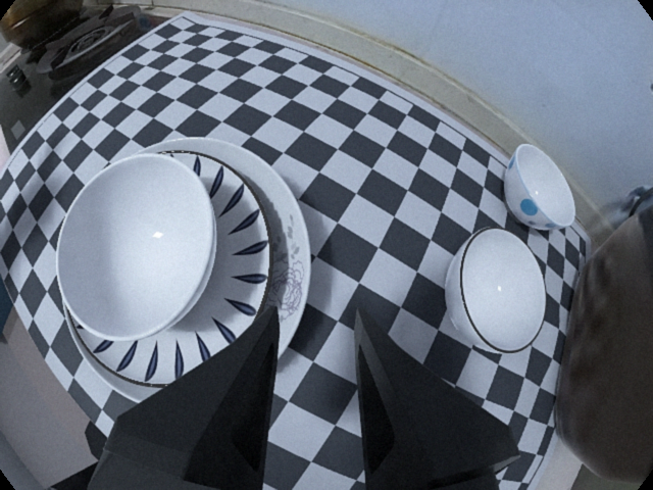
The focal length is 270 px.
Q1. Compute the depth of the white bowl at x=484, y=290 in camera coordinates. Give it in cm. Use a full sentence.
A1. Along the camera's viewing axis, the white bowl at x=484, y=290 is 24.5 cm out.

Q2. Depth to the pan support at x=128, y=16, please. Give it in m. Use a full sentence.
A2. From the viewpoint of this photo, the pan support at x=128, y=16 is 0.287 m away.

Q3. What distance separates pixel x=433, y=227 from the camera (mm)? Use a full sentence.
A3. In camera coordinates, pixel x=433, y=227 has a depth of 271 mm.

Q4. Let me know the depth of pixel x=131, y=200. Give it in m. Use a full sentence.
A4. Pixel x=131, y=200 appears at a camera distance of 0.164 m.

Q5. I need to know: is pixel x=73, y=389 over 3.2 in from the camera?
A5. Yes.

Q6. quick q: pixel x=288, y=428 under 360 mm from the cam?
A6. Yes.

